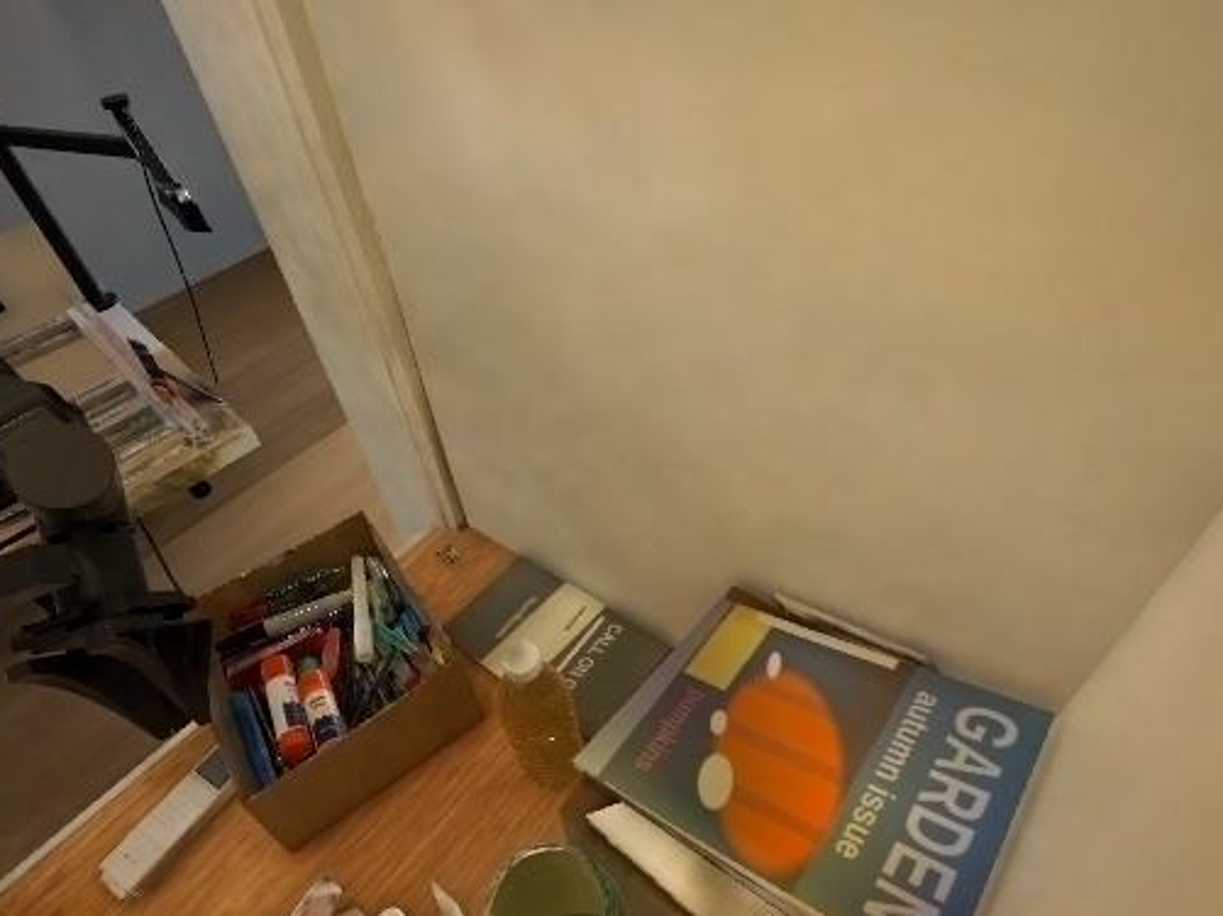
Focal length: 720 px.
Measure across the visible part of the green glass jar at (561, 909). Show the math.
Physical span ≈ 8.9 cm
Edges: (483, 909), (626, 909)
Apparent span = 626 − 483 = 143 px
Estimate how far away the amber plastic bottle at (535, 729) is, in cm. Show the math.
Physical span ≈ 5.7 cm
Edges: (507, 738), (576, 717)
Apparent span = √((576 − 507)² + (738 − 717)²) = 72 px
Distance = focal length × physical span ÷ apparent span = 720 × 5.7 ÷ 72 = 57.0 cm
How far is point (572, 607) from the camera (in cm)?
76.2
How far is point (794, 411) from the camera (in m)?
0.436
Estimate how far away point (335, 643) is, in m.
0.700
